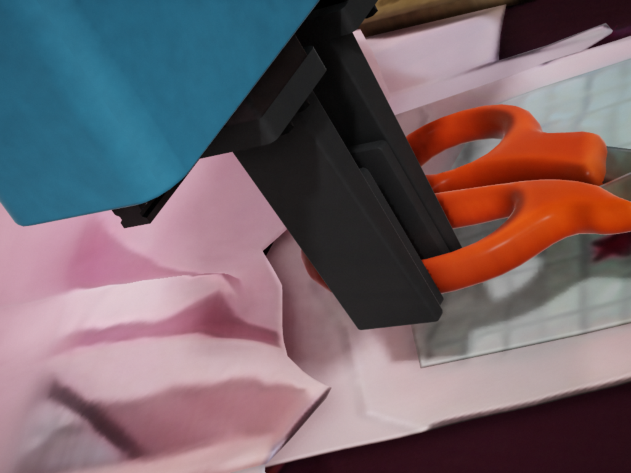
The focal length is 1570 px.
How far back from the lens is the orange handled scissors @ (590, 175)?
15 inches
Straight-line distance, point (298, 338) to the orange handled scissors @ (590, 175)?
4 inches
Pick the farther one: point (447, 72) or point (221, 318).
point (447, 72)
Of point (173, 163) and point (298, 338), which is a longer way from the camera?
point (298, 338)
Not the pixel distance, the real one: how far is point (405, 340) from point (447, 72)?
6 inches
